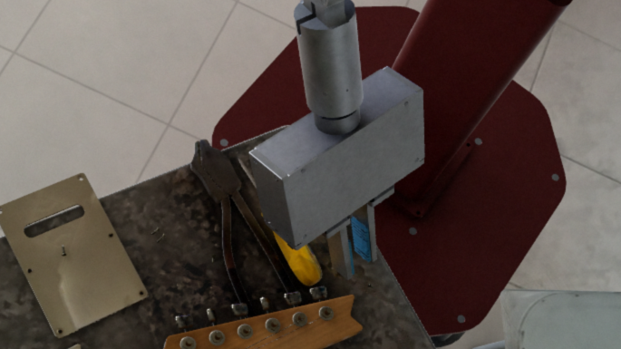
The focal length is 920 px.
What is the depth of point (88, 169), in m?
1.689
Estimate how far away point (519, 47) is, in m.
1.039
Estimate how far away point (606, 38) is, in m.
2.064
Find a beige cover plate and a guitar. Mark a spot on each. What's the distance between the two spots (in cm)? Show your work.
Beige cover plate: at (89, 271), depth ≈ 84.2 cm
Guitar: at (251, 344), depth ≈ 81.0 cm
Offset in the image plane ≈ 16.5 cm
Depth offset = 84.2 − 81.0 = 3.2 cm
Total distance = √(offset in the image plane² + depth offset²) = √(16.5² + 3.2²) = 16.8 cm
